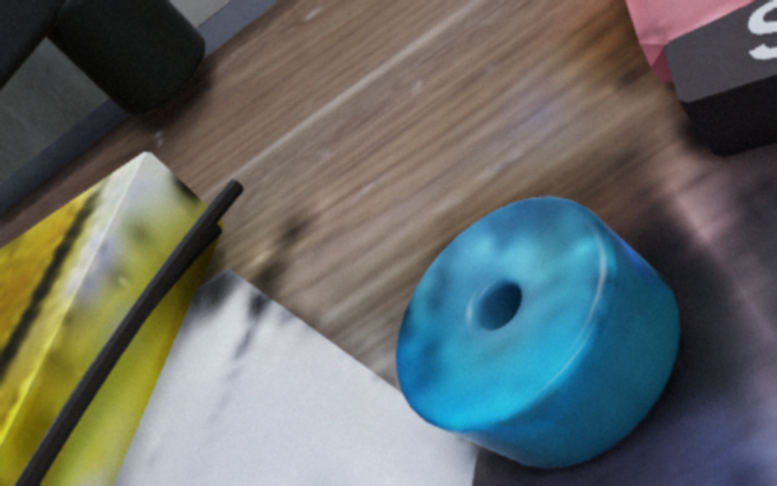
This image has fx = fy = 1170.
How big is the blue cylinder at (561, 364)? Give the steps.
Real span ≈ 5.9 cm
Edges: (440, 254), (632, 429)
Apparent span = √((632 − 440)² + (429 − 254)²) = 260 px
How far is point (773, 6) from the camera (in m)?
0.275
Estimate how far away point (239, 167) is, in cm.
43.5
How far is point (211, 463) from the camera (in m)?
0.328
